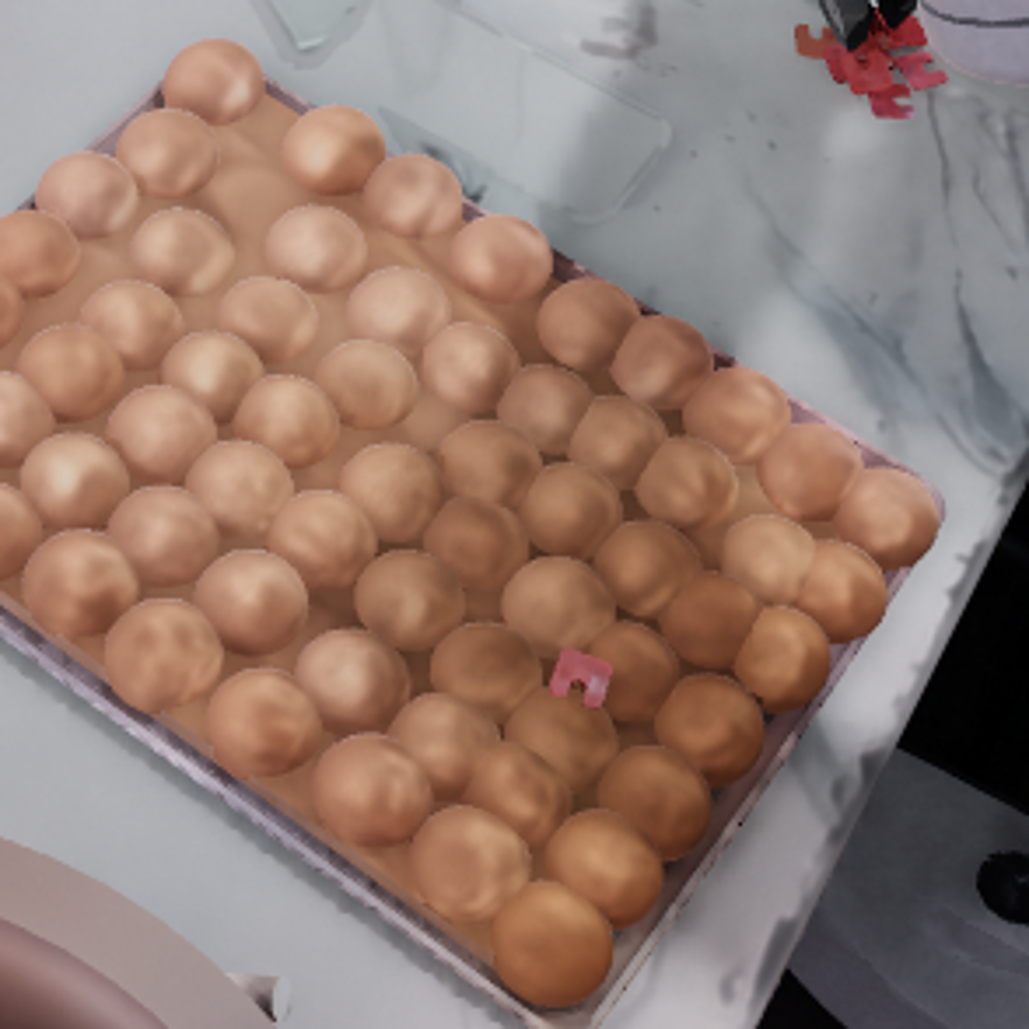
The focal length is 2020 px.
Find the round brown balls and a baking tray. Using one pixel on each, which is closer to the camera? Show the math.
Round brown balls: pixel (323, 526), depth: about 88.1 cm
Baking tray: pixel (568, 1027), depth: about 79.9 cm
Compare the depths: 79.9 < 88.1
Closer to the camera: baking tray
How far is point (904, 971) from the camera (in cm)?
122.3
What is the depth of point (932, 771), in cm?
126.8
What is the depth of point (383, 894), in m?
0.826
